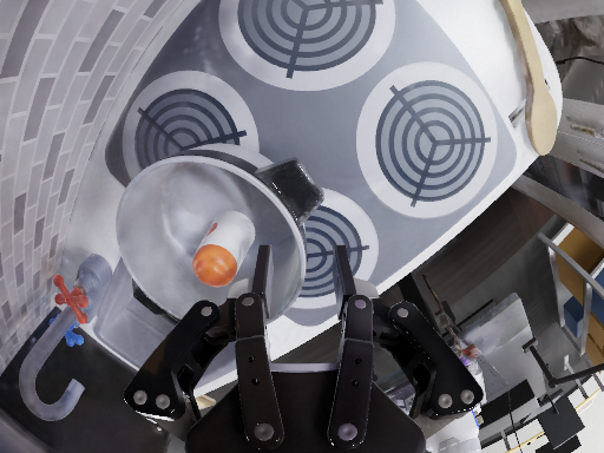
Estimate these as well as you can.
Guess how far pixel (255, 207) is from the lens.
Roughly 19.1 cm

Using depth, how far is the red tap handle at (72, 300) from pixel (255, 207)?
Roughly 20.6 cm

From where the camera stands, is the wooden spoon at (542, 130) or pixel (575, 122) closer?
The wooden spoon at (542, 130)

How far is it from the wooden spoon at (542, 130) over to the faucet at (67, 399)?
Roughly 53.2 cm

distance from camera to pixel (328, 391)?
Roughly 8.0 cm

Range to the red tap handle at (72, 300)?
Roughly 17.9 cm

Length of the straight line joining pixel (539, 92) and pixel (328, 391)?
Roughly 24.5 cm

